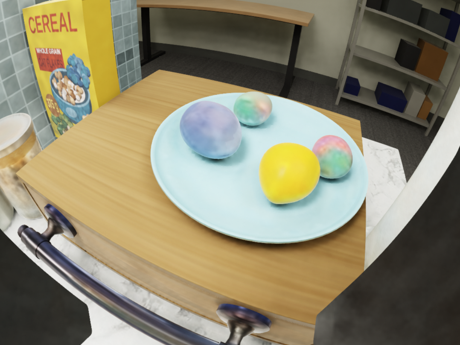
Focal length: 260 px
Input: on the wrist cam picture how far up or down is the yellow cereal box at <58, 45> from where the fingers aim
A. up by 10.3 inches
B. down by 10.3 inches
Output: A
Input: Left of the end effector or right of it, where's the yellow fruit at <289, 162>?
A. left
B. right
Output: B
Input: The yellow cereal box at <58, 45> - right of the hand or not?
A. No
B. Yes
Output: A
Input: how far left right up down to get on the spot at pixel <102, 124>
A. right by 6.8 inches, down by 5.3 inches
B. left by 6.8 inches, up by 5.3 inches
C. right by 6.8 inches, up by 5.3 inches
D. left by 6.8 inches, down by 5.3 inches
Output: B
